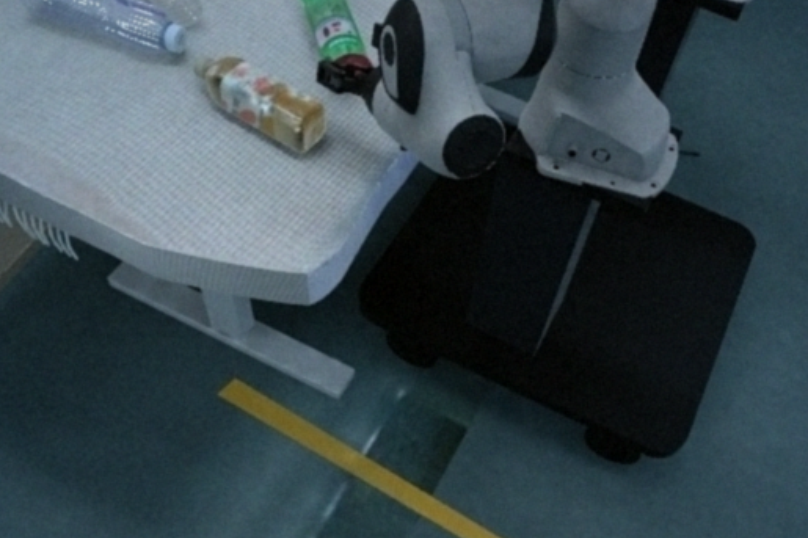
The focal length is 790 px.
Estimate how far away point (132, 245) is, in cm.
95.9
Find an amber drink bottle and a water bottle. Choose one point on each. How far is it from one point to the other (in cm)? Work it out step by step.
Amber drink bottle: at (291, 113), depth ~ 100.3 cm
Water bottle: at (134, 18), depth ~ 106.7 cm
Difference across the image ~ 26.8 cm
Depth difference = 106.7 - 100.3 = 6.4 cm
Total distance = sqrt(difference across the image**2 + depth difference**2) = sqrt(26.8**2 + 6.4**2) = 27.6 cm
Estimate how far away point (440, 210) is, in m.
1.769
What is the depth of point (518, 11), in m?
0.777
